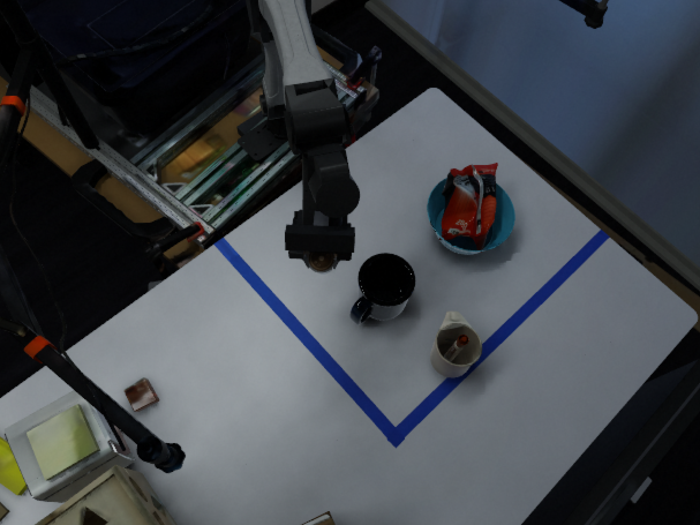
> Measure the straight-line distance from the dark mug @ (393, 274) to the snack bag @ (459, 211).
0.177 meters
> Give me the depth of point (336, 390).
1.049 meters
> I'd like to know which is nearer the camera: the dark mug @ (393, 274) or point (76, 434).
Point (76, 434)
